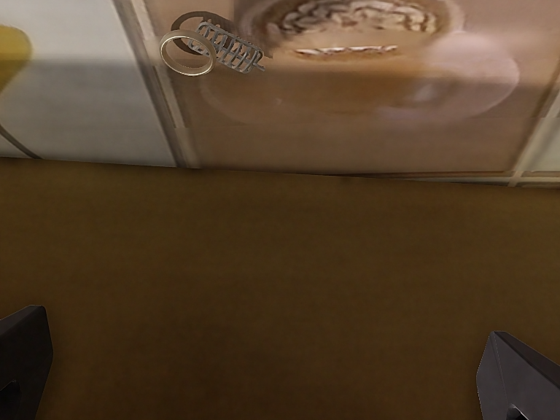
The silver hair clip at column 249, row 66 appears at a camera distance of 13.0 centimeters.
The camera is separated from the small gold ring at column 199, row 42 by 12.1 centimeters.
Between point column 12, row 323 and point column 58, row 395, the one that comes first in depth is point column 12, row 323.
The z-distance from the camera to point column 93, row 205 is 16.3 centimeters.
